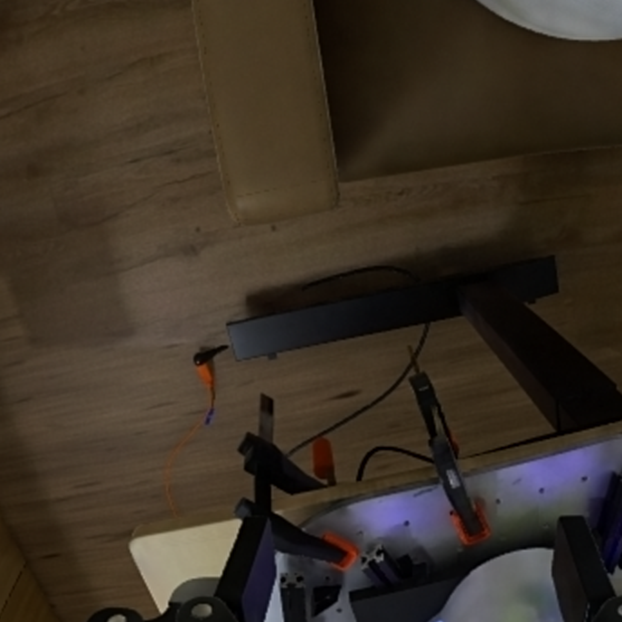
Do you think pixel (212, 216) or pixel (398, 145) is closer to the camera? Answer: Pixel (398, 145)
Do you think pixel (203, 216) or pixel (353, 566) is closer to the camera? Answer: Pixel (353, 566)
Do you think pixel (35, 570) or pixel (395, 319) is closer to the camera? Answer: Pixel (395, 319)
